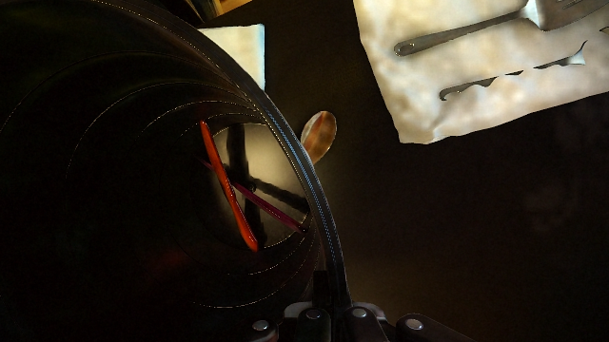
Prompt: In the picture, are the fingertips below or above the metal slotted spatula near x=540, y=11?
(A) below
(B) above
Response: A

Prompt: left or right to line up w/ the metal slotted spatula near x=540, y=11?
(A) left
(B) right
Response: B

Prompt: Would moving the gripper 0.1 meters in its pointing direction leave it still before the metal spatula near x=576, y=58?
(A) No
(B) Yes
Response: B

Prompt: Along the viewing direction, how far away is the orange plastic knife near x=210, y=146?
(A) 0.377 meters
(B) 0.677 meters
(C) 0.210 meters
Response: A

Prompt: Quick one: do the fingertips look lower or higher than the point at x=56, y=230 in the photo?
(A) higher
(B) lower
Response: B

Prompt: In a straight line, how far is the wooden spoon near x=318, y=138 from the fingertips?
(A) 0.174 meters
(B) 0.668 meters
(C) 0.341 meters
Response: C

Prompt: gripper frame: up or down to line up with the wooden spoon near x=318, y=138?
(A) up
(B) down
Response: A

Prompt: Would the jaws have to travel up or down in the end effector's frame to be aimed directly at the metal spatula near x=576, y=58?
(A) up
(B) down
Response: A

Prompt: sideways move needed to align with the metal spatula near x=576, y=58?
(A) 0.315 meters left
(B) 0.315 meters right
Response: B

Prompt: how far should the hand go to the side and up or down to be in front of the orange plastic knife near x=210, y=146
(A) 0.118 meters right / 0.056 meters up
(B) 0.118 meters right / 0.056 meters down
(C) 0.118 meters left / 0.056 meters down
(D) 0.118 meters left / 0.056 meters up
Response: D

